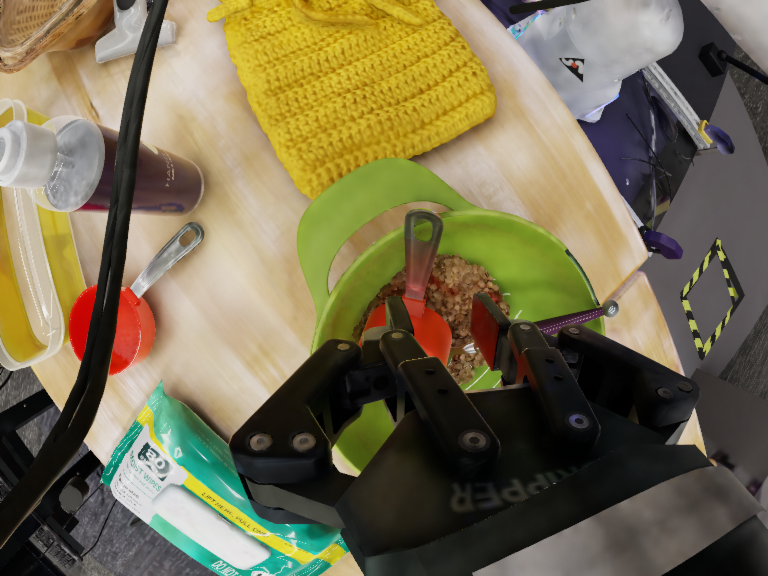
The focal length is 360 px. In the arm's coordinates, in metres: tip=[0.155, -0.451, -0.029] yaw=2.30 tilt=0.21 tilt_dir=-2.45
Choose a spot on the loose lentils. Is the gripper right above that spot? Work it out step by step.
Loose lentils: at (435, 287)
Spot straight below the gripper: (418, 294)
Gap right in the image ≈ 0.019 m
Gap up in the image ≈ -0.002 m
Image right, in the arm's axes = (cos(yaw), sin(yaw)) = (cos(2.30), sin(2.30)) = (-0.666, 0.746)
Image up, in the arm's axes = (-sin(yaw), cos(yaw)) = (-0.746, -0.666)
Move = gap right × image right + gap up × image up = 0.019 × (-0.666, 0.746) + (-0.002) × (-0.746, -0.666) = (-0.011, 0.016) m
New position = tip + move = (0.155, -0.451) + (-0.011, 0.016) = (0.144, -0.435) m
Distance to move = √((-0.011)² + 0.016²) = 0.019 m
Lined up (within 0.02 m)? 0.019 < 0.02, so yes
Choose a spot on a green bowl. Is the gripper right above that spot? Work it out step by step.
Green bowl: at (489, 237)
Spot straight below the gripper: (418, 294)
Gap right in the image ≈ 0.052 m
Gap up in the image ≈ 0.034 m
Image right, in the arm's axes = (cos(yaw), sin(yaw)) = (cos(2.30), sin(2.30)) = (-0.666, 0.746)
Image up, in the arm's axes = (-sin(yaw), cos(yaw)) = (-0.746, -0.666)
Move = gap right × image right + gap up × image up = 0.052 × (-0.666, 0.746) + 0.034 × (-0.746, -0.666) = (-0.060, 0.016) m
New position = tip + move = (0.155, -0.451) + (-0.060, 0.016) = (0.095, -0.435) m
Distance to move = √((-0.060)² + 0.016²) = 0.062 m
Lined up (within 0.02 m)? 0.062 ≥ 0.02, so no
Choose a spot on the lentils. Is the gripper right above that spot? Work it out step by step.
Lentils: at (465, 316)
Spot straight below the gripper: (418, 294)
Gap right in the image ≈ 0.044 m
Gap up in the image ≈ -0.026 m
Image right, in the arm's axes = (cos(yaw), sin(yaw)) = (cos(2.30), sin(2.30)) = (-0.666, 0.746)
Image up, in the arm's axes = (-sin(yaw), cos(yaw)) = (-0.746, -0.666)
Move = gap right × image right + gap up × image up = 0.044 × (-0.666, 0.746) + (-0.026) × (-0.746, -0.666) = (-0.010, 0.050) m
New position = tip + move = (0.155, -0.451) + (-0.010, 0.050) = (0.145, -0.401) m
Distance to move = √((-0.010)² + 0.050²) = 0.051 m
Lined up (within 0.02 m)? 0.051 ≥ 0.02, so no
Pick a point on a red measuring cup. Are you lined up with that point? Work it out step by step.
Red measuring cup: at (133, 334)
Spot straight below the gripper: (418, 294)
Gap right in the image ≈ -0.233 m
Gap up in the image ≈ -0.036 m
Image right, in the arm's axes = (cos(yaw), sin(yaw)) = (cos(2.30), sin(2.30)) = (-0.666, 0.746)
Image up, in the arm's axes = (-sin(yaw), cos(yaw)) = (-0.746, -0.666)
Move = gap right × image right + gap up × image up = -0.233 × (-0.666, 0.746) + (-0.036) × (-0.746, -0.666) = (0.182, -0.150) m
New position = tip + move = (0.155, -0.451) + (0.182, -0.150) = (0.337, -0.601) m
Distance to move = √(0.182² + (-0.150)²) = 0.236 m
Lined up (within 0.02 m)? 0.236 ≥ 0.02, so no
